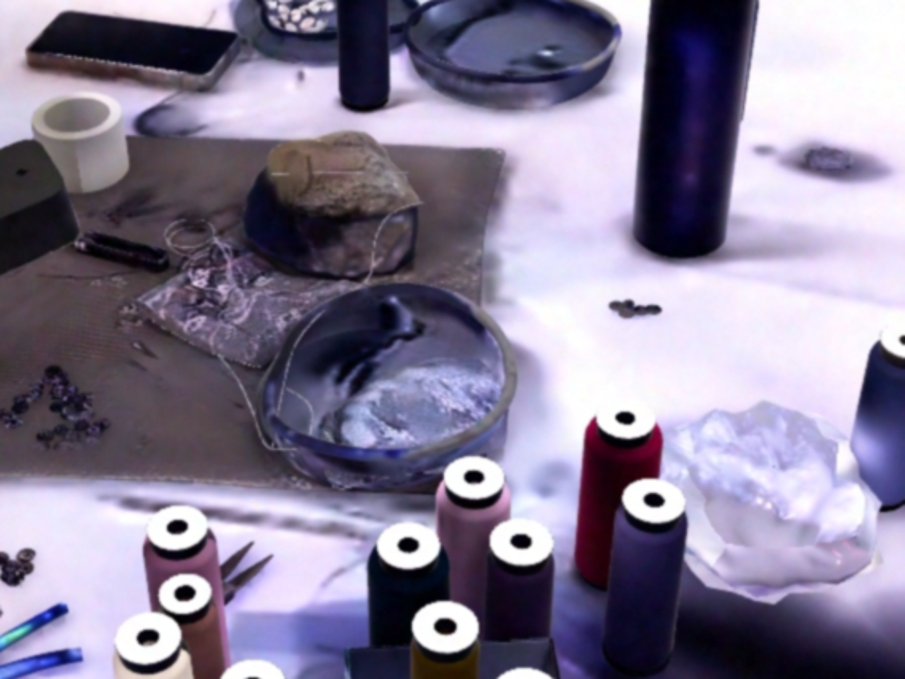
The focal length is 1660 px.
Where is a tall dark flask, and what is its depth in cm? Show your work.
Position in the image: (697, 143)
Edges: (642, 87), (744, 95)
Size in the image = √((744 - 642)² + (95 - 87)²) = 102 px
Real size ≈ 6.1 cm
Depth = focal length · real size / size in the image = 1660 · 6.1 / 102 = 99.3 cm
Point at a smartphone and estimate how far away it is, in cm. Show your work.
Position in the image: (64, 43)
Edges: (35, 37), (230, 63)
Size in the image = √((230 - 35)² + (63 - 37)²) = 197 px
Real size ≈ 16.3 cm
Depth = focal length · real size / size in the image = 1660 · 16.3 / 197 = 137.4 cm
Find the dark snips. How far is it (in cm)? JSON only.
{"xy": [115, 252], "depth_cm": 110.2}
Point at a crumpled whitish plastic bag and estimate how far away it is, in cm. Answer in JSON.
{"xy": [764, 469], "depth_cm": 87.3}
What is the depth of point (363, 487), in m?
0.923
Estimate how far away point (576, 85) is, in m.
1.241
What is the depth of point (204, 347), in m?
1.026
